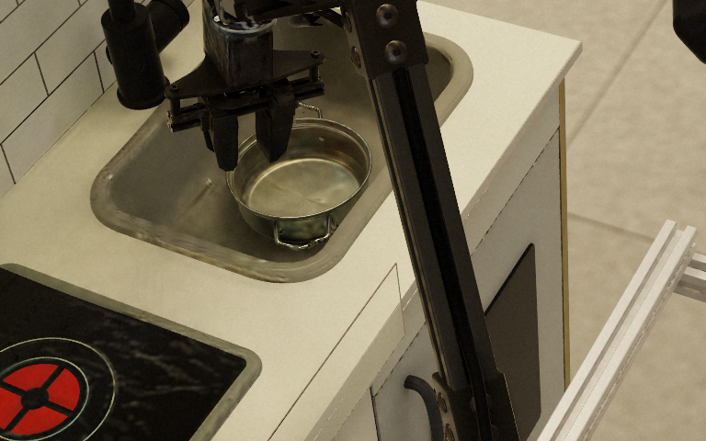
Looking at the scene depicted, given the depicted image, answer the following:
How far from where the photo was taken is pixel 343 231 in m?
0.96

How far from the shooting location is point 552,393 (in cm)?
128.5

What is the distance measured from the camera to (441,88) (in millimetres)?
1097

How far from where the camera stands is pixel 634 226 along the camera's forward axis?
1893 millimetres

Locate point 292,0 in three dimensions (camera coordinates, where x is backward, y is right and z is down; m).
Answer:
(-0.597, -0.023, -0.083)

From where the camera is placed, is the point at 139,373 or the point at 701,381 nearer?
the point at 139,373

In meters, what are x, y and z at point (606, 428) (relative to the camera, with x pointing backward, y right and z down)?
(-1.686, 0.269, 0.221)

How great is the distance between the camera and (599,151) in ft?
6.54

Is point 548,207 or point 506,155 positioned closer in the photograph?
point 506,155

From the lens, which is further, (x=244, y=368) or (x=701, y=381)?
(x=701, y=381)

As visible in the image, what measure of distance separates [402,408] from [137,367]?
18.6 cm

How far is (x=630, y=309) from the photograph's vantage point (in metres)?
0.92

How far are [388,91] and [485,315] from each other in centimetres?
50.5

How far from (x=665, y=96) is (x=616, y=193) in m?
0.19

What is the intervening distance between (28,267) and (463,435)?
0.42 metres

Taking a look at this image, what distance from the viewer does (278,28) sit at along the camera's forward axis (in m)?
1.13

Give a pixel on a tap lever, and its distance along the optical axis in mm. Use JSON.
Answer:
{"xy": [185, 20], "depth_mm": 1079}

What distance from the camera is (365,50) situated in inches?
23.33
